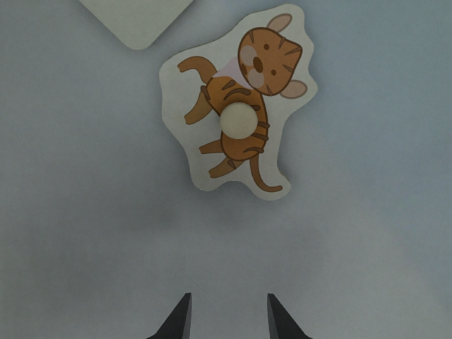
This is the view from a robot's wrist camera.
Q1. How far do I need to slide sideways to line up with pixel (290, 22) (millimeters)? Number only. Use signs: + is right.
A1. +20

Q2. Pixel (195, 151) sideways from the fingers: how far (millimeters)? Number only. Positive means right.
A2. -12

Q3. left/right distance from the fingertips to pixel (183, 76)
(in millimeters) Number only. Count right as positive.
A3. -15

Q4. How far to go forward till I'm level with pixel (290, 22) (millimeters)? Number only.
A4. 23

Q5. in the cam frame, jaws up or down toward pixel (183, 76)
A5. up

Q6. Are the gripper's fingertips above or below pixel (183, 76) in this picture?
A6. below

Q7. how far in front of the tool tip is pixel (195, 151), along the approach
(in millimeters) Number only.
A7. 30

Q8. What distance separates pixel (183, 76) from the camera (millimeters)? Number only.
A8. 140

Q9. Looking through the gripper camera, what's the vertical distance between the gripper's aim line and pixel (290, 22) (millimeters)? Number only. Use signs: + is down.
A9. -87

